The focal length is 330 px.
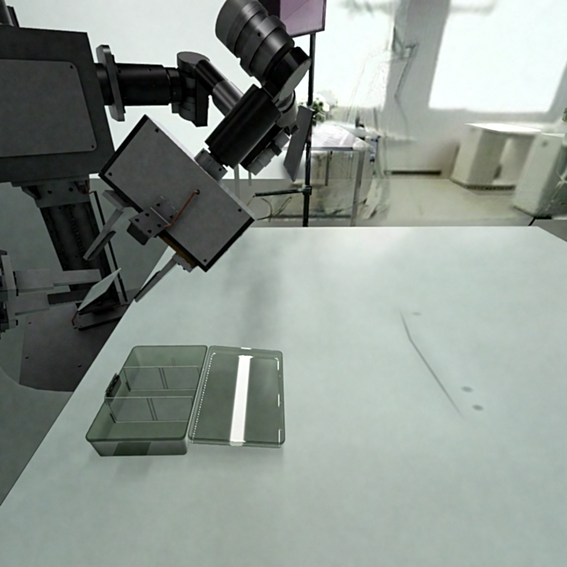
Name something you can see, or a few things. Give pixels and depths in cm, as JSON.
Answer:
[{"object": "clear long divider", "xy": [188, 381], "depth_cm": 49.1}]

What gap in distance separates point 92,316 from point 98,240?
3.272 ft

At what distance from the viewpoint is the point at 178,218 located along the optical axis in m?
0.36

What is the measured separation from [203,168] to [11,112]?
61.7 cm

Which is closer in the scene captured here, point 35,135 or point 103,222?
point 35,135

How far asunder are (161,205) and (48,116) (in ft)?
1.91

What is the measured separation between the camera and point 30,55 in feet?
2.15

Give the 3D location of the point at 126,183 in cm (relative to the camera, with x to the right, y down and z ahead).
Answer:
(-16.7, -10.6, 35.2)

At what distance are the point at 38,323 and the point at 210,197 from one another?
121.6 cm

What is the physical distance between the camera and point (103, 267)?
119.2 centimetres

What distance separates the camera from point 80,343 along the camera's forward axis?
1.13 meters

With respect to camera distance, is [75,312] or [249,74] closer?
[249,74]

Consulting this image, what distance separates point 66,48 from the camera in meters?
0.68

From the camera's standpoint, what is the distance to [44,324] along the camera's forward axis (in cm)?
121.1

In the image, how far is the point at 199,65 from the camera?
2.626ft

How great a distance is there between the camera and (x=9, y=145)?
2.288ft

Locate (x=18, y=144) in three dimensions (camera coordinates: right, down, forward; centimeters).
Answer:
(-56.5, -29.7, 70.4)

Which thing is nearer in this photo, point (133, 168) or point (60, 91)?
point (133, 168)
